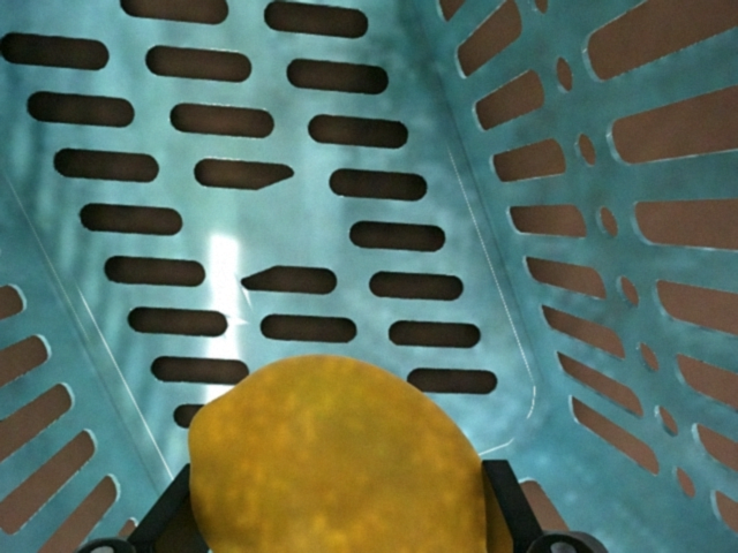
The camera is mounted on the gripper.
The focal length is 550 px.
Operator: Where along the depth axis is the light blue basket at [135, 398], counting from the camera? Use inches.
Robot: Depth: 8.9 inches.
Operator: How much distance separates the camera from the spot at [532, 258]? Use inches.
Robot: The camera is 9.3 inches from the spot at [532, 258].
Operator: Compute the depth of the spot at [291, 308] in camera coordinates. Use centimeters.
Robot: Looks like 22.4 centimeters.
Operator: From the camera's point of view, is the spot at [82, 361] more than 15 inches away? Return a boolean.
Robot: false
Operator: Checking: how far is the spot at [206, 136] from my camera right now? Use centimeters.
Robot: 21.2 centimeters from the camera.
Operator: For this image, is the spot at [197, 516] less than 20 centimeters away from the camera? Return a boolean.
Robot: true
